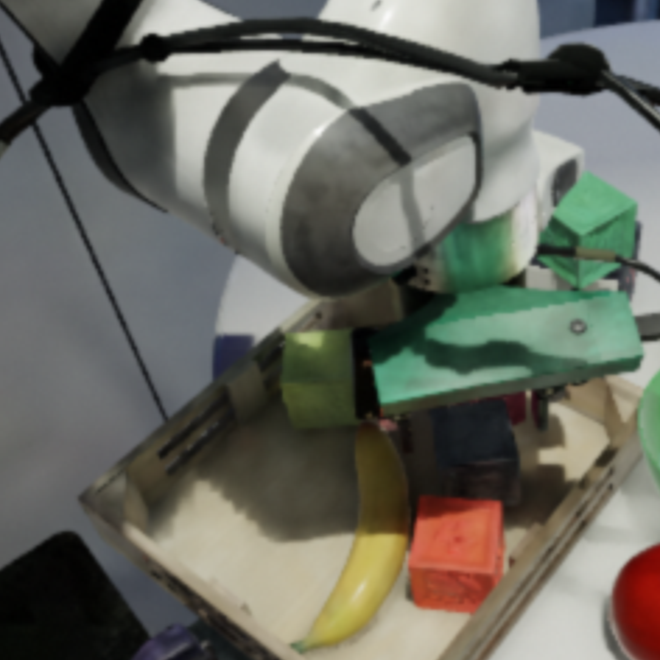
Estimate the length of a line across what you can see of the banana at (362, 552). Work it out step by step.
Physical size: about 14.6 cm
Edge pixels: (333, 645), (395, 447)
Size in pixels = sqrt((395 - 333)^2 + (645 - 447)^2) = 207 px
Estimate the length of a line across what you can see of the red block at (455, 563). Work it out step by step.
Physical size: about 7.4 cm
Edge pixels: (452, 612), (461, 497)
Size in pixels = sqrt((461 - 452)^2 + (612 - 497)^2) = 115 px
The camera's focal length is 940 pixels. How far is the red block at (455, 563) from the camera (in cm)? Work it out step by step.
Depth = focal length * physical size / size in pixels = 940 * 7.4 / 115 = 60.5 cm
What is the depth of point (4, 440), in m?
1.314
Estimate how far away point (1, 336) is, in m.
1.226
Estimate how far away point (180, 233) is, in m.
1.326
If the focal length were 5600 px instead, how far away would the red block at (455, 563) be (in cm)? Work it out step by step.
Depth = focal length * physical size / size in pixels = 5600 * 7.4 / 115 = 360.3 cm
